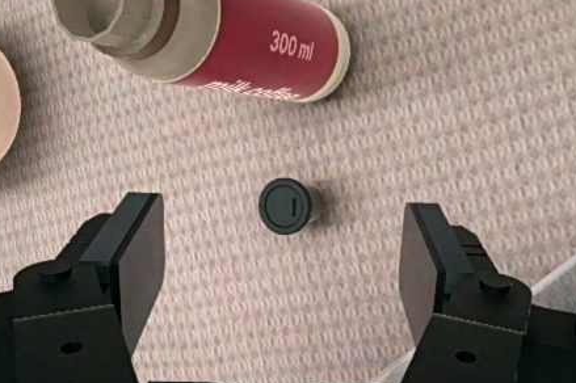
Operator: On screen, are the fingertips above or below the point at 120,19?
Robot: The fingertips appear below the point at 120,19 in the photo.
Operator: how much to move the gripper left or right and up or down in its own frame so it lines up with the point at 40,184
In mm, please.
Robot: Aligning the claw with the point at 40,184 in the gripper's frame takes 176 millimeters to the left and 96 millimeters down.
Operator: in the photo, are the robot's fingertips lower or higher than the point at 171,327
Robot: The robot's fingertips are higher in the photo.
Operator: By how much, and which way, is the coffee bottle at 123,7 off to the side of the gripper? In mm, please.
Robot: Maybe 55 millimeters to the left.
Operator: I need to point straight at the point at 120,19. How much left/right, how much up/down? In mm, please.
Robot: 56 millimeters to the left and 37 millimeters up, roughly.
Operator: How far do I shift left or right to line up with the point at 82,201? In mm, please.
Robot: Probably 143 millimeters to the left.
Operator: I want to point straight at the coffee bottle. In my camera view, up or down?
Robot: Up.
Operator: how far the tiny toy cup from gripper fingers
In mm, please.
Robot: Estimated at 219 millimeters.
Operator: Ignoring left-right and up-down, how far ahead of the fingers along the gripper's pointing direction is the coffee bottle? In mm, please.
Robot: Close to 103 millimeters.
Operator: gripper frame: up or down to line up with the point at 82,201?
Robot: For pointing at the point at 82,201, the required vertical shift in the gripper's own frame is down.
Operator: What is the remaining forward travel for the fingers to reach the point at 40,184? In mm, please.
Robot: 321 millimeters in the pointing direction.
